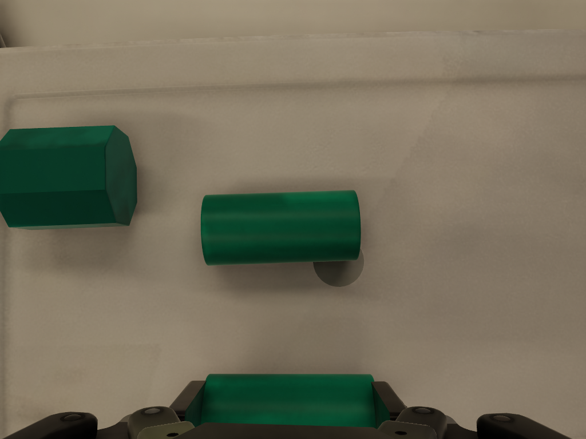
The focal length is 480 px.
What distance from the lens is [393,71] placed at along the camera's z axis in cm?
21.3

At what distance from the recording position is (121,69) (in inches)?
8.31

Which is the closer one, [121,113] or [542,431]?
[542,431]

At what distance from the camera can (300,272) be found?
0.206 meters

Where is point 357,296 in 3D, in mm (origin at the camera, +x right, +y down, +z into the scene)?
(28, 33, 206)

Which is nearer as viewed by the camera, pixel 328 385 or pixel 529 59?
pixel 328 385

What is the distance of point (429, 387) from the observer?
203mm

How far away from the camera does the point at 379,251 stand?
20.8 cm

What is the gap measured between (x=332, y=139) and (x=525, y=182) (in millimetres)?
87

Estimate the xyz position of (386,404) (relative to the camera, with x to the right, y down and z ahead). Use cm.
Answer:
(2.7, 5.4, 14.1)

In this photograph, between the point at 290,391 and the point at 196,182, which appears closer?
the point at 290,391

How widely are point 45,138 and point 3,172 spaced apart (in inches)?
0.73

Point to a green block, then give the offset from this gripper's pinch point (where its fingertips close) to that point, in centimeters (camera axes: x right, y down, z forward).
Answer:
(34, 175), offset (-9.0, -8.4, -0.5)

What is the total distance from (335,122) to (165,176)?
0.078 meters

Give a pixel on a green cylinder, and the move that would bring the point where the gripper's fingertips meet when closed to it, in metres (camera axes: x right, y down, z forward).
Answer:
(224,235), offset (-0.024, -0.063, 0.004)

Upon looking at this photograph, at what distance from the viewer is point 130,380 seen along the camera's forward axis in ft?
0.660

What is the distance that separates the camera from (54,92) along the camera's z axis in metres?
0.210

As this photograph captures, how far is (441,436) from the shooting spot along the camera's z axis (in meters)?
0.113

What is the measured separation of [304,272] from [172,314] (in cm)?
5.9
